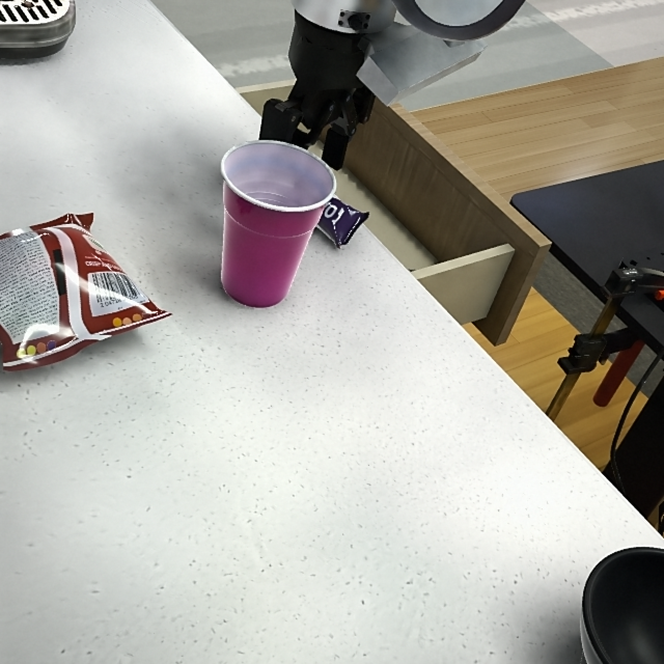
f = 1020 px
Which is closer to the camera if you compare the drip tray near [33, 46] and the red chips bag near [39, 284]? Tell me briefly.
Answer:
The red chips bag, I think.
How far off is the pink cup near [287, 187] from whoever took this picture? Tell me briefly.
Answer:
Close to 84.5 centimetres.
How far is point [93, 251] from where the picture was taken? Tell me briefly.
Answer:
78.7 centimetres.
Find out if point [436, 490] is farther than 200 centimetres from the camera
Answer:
nope
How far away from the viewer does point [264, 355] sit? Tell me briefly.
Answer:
It's 81.5 centimetres away.
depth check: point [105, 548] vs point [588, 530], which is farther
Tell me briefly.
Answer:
That's point [588, 530].
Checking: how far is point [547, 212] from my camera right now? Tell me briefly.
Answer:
Maybe 119.2 centimetres.
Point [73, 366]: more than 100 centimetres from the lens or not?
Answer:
nope
